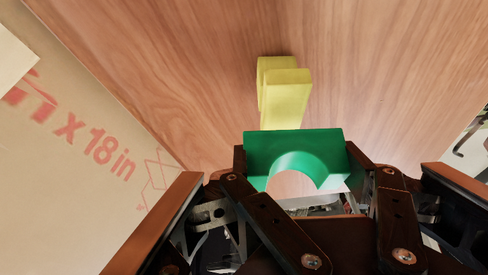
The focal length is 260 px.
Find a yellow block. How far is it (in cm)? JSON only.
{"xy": [285, 112], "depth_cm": 18.3}
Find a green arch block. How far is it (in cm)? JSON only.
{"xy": [289, 145], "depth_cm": 15.5}
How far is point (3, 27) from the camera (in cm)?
18.3
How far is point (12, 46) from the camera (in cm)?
19.0
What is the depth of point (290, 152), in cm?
15.4
